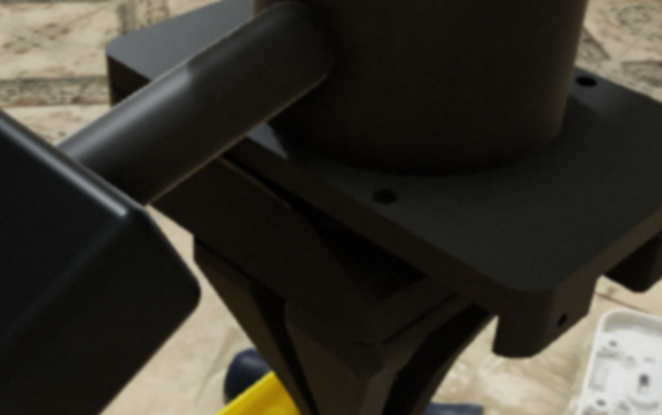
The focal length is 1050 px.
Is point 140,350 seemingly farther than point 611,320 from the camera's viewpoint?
No

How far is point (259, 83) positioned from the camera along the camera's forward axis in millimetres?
152

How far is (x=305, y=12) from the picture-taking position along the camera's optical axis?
15.9 centimetres

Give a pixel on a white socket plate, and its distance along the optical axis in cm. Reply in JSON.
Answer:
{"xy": [649, 400], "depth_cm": 37.1}

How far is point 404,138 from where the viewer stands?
0.165 meters

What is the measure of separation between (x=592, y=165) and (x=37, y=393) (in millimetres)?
98

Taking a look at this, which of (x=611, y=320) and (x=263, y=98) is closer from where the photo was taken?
(x=263, y=98)

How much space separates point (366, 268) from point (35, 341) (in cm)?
6.9

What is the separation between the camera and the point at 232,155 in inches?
7.16

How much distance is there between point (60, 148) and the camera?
140 millimetres

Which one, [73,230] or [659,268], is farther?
[659,268]

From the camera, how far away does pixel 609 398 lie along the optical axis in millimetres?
370

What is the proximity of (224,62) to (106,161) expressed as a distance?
0.078 feet

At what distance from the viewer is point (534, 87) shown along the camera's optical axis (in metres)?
0.167

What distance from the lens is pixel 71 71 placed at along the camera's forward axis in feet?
6.783

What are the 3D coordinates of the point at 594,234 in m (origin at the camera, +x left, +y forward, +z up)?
(-0.040, 0.159, -0.004)

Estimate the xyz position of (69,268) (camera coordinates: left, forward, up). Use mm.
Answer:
(31, 123, -7)
